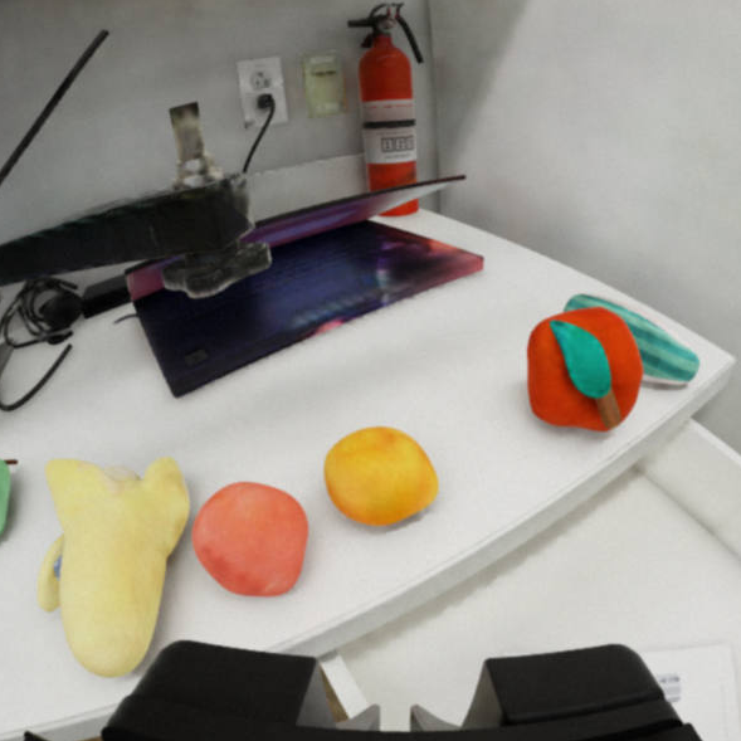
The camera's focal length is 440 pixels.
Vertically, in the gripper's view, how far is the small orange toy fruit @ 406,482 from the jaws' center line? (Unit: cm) 5.7 centimetres up.
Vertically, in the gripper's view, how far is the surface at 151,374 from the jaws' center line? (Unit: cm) 9.4 centimetres up.
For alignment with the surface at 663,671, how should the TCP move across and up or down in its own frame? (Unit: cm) 21.9 centimetres right / 12.9 centimetres down.
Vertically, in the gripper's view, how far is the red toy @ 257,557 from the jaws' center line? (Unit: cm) 3.5 centimetres up.
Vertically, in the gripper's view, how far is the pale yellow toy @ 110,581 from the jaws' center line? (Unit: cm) 3.1 centimetres up.
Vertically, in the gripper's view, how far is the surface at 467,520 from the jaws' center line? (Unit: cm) 3.1 centimetres up.
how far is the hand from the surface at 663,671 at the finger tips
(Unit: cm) Roughly 27.9 centimetres.
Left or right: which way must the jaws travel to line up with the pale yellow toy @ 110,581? Left.
